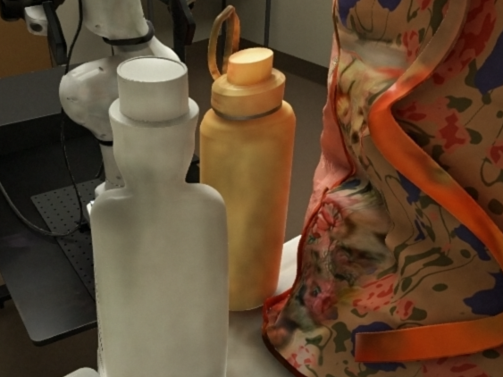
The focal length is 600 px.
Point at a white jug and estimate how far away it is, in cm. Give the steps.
Location: (168, 336)
Endpoints: (93, 271), (228, 263)
Apparent size = √((228 − 93)² + (271 − 263)²) = 135 px
Physical size ≈ 9.0 cm
Distance from the camera = focal length × physical size ÷ apparent size = 600 × 9.0 ÷ 135 = 40.0 cm
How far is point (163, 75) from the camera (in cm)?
37.2
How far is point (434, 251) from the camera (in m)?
0.460
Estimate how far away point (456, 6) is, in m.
0.374
